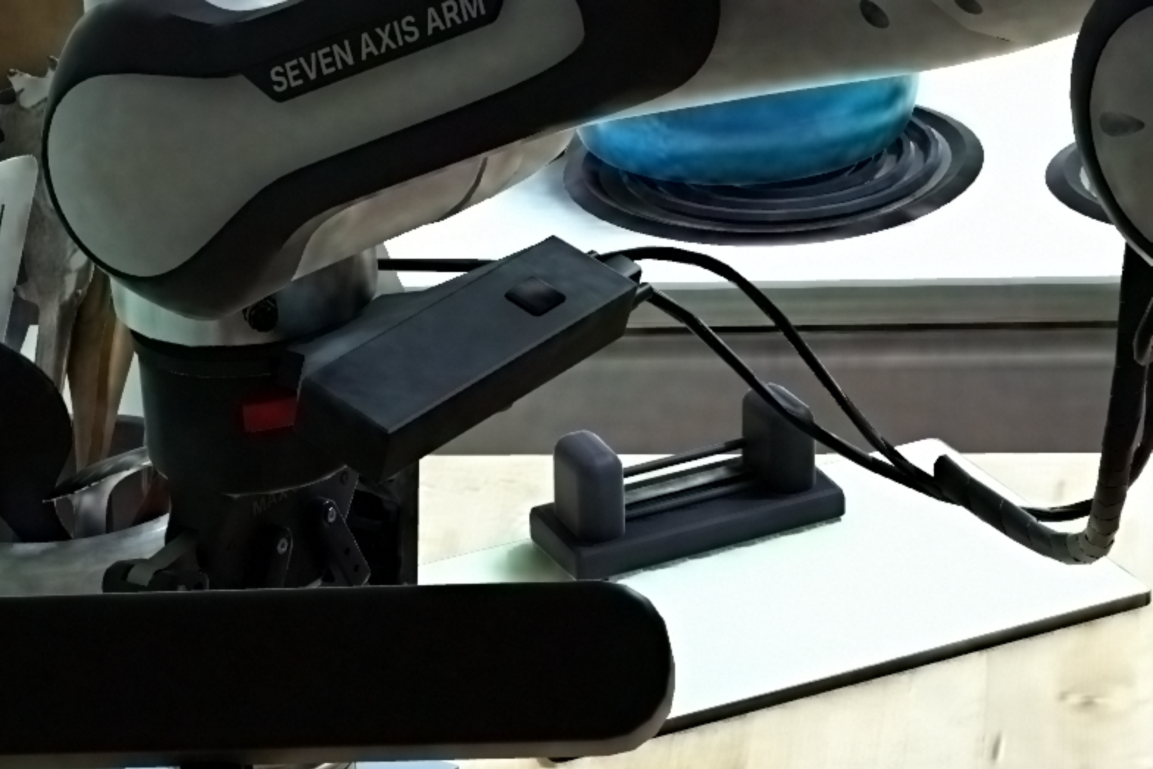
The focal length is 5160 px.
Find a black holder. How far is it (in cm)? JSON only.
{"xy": [733, 491], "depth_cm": 240.9}
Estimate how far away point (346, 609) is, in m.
0.945
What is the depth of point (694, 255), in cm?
173.1
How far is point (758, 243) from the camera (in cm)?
273.6
